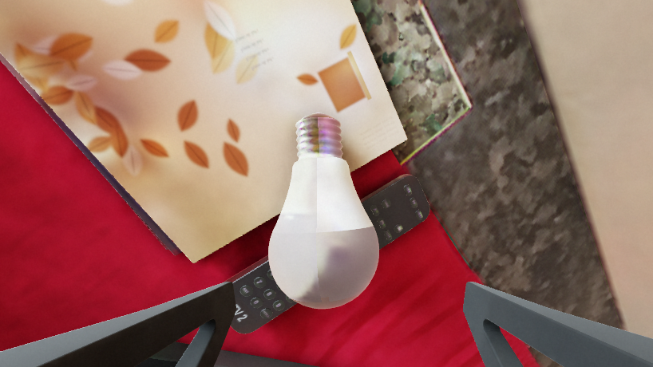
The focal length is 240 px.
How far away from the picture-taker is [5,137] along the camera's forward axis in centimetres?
14.7

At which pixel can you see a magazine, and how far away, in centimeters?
(120, 191), 15.2 centimeters

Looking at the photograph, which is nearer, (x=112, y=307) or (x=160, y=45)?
(x=160, y=45)

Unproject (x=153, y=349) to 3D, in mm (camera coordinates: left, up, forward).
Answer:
(42, -42, 63)

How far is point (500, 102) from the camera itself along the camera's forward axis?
183 mm

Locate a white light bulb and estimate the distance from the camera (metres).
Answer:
(317, 243), 0.106 metres

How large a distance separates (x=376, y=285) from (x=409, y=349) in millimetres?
86

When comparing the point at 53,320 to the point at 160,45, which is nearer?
the point at 160,45

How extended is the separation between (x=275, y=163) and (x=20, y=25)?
12.5 centimetres

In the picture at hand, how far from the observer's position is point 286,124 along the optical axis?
0.153 m

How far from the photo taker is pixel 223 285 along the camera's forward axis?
0.094 meters

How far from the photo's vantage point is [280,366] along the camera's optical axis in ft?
0.628

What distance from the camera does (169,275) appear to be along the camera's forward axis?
0.566 ft

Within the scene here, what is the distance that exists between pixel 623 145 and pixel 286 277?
0.840ft

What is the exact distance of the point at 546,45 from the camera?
0.167m

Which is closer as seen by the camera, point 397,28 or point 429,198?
point 397,28

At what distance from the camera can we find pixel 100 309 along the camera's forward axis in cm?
17.1

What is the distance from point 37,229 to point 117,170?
6.3 cm

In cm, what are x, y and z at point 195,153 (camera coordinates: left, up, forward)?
(7.3, 1.6, 15.0)
